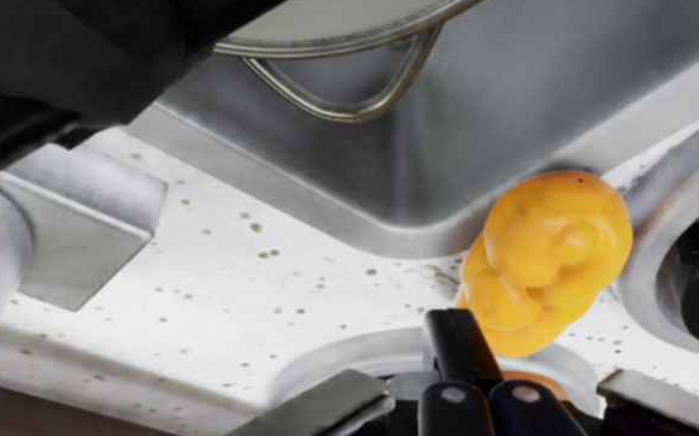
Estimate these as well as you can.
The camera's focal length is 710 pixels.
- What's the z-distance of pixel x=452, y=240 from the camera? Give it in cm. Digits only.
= 19.9
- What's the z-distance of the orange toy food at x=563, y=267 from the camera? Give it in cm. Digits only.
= 17.5
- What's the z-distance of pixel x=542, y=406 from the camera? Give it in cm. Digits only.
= 11.9
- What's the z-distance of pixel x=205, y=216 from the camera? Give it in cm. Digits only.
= 19.7
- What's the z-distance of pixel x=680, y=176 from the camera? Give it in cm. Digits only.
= 17.0
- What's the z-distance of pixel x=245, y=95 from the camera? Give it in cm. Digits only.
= 17.8
